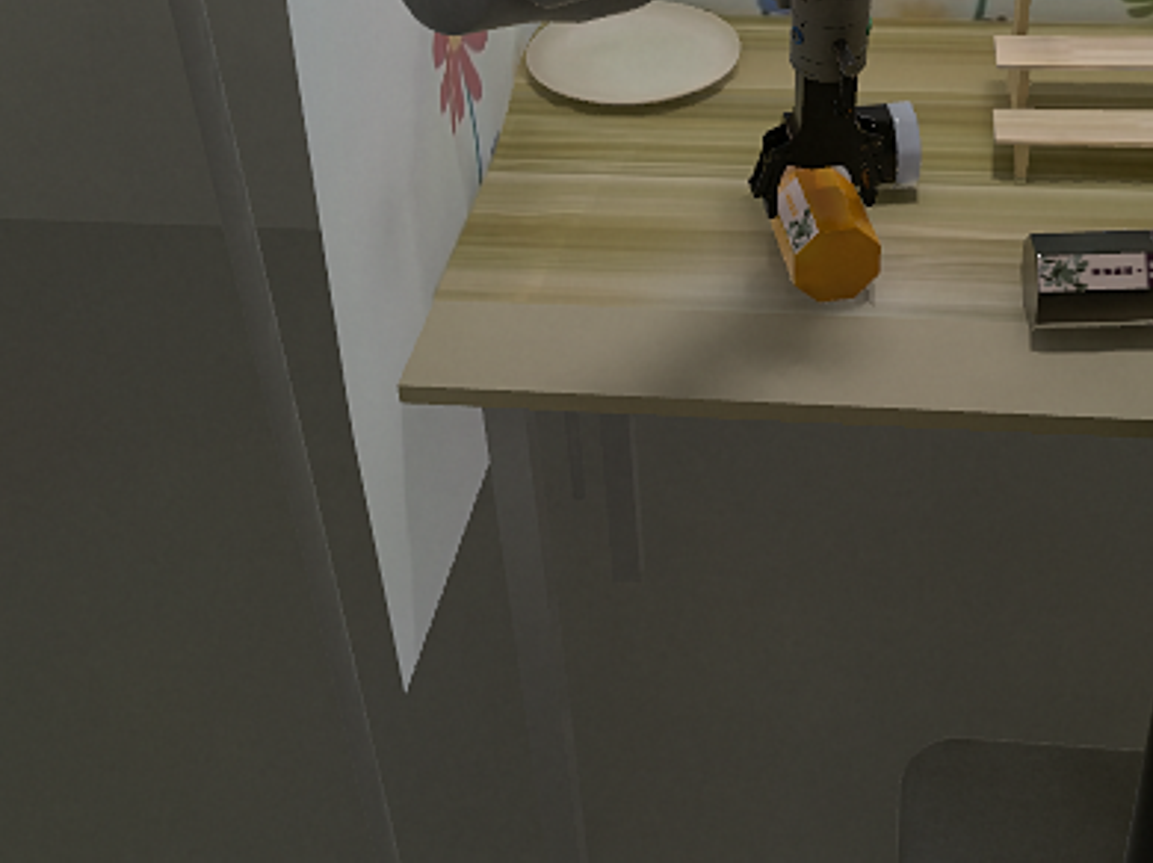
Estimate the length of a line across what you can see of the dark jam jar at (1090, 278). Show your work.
True span ≈ 7.1 cm
Edges: (1090, 230), (1090, 324)
Span in the image = 324 − 230 = 94 px
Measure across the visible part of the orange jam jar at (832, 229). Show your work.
True span ≈ 7.5 cm
Edges: (780, 249), (868, 216)
Span in the image = √((868 − 780)² + (249 − 216)²) = 94 px
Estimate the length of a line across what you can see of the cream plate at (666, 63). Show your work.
True span ≈ 21.2 cm
Edges: (535, 79), (736, 33)
Span in the image = √((736 − 535)² + (79 − 33)²) = 206 px
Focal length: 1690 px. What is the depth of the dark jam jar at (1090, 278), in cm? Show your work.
Distance from the camera = focal length × true span / span in the image = 1690 × 7.1 / 94 = 127.6 cm
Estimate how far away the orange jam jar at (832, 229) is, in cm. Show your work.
Distance from the camera = focal length × true span / span in the image = 1690 × 7.5 / 94 = 134.8 cm
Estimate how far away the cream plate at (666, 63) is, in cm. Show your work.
Distance from the camera = focal length × true span / span in the image = 1690 × 21.2 / 206 = 173.9 cm
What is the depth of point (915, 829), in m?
1.523
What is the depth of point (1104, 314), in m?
1.274
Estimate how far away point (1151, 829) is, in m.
1.259
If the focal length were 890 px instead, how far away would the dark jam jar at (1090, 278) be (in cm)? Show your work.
Distance from the camera = focal length × true span / span in the image = 890 × 7.1 / 94 = 67.2 cm
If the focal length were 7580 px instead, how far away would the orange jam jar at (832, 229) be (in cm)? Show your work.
Distance from the camera = focal length × true span / span in the image = 7580 × 7.5 / 94 = 604.8 cm
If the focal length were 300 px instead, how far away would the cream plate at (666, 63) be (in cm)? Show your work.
Distance from the camera = focal length × true span / span in the image = 300 × 21.2 / 206 = 30.9 cm
